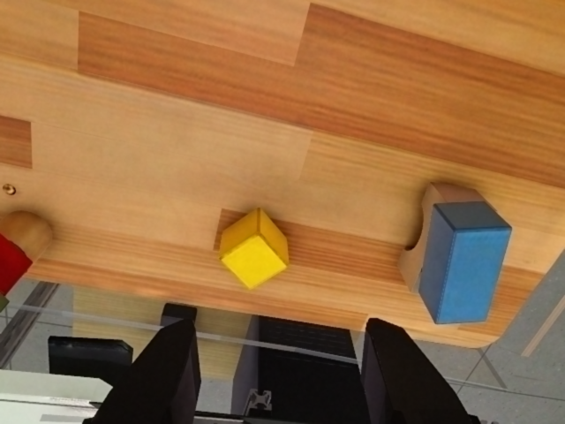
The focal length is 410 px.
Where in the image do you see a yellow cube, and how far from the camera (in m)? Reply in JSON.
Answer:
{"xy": [251, 246], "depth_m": 0.228}

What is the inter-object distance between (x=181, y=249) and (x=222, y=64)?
4.62 inches

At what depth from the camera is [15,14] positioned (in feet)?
0.64

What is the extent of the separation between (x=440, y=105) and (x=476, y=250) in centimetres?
8.1

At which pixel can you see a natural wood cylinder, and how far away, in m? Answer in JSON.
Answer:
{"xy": [15, 225], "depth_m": 0.231}

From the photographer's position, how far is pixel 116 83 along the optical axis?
0.697 feet

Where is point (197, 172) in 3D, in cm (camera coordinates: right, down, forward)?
(-4.9, -2.3, 23.8)

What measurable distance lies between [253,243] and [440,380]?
0.14 m

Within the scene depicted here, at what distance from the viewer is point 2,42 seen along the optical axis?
20.1cm

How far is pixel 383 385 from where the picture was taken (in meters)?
0.11

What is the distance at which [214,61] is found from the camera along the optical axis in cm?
20.9

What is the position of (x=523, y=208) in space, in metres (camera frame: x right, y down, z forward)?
(0.151, -0.002, 0.259)

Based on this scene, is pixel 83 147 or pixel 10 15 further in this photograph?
pixel 83 147

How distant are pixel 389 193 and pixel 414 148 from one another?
3.0 cm

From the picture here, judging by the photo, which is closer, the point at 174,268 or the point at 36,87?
the point at 36,87

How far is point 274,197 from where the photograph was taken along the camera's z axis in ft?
0.81

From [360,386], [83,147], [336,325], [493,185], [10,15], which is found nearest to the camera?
[10,15]

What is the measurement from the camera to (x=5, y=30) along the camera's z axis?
0.651 feet

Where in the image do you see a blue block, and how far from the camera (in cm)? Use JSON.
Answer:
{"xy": [481, 246], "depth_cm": 20.0}

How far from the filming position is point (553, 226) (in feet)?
0.87
